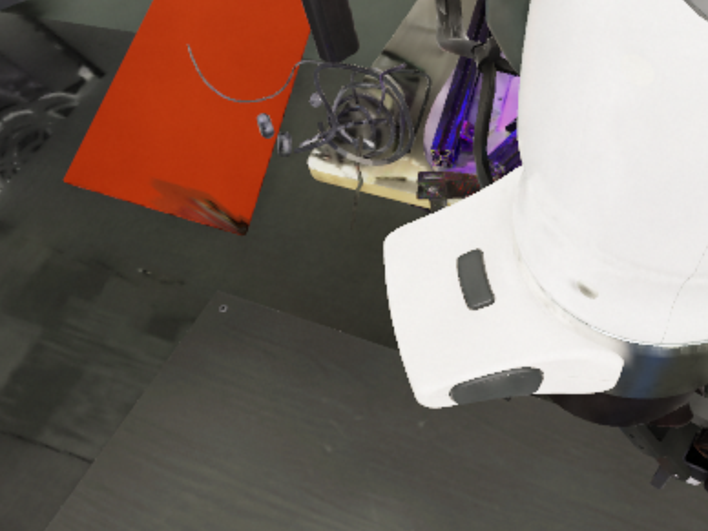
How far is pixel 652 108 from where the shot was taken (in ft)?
0.516

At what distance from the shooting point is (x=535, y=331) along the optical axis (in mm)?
254

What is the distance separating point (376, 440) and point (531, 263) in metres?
0.477

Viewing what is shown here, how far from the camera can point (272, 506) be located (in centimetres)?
68.0

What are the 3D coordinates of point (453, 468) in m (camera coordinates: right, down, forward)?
(0.082, 0.167, 0.667)

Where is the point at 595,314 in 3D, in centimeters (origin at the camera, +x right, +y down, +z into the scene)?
(7.0, 1.4, 23.4)

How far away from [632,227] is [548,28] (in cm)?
4.9

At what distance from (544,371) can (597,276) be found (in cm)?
4.8

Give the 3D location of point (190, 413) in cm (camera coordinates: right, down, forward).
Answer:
(-15.0, 13.6, 75.6)

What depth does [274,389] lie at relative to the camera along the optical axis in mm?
753

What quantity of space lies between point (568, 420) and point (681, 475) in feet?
0.987

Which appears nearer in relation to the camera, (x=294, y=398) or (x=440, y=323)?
(x=440, y=323)

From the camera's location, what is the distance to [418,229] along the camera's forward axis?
11.34 inches

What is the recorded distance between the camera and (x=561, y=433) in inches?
26.21

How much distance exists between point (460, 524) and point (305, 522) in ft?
0.417

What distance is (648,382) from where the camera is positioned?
0.258 m

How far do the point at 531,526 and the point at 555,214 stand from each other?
47.4 centimetres

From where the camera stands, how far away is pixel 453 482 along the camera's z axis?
25.93 inches

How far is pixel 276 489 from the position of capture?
689 mm

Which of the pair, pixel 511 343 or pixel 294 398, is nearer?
pixel 511 343
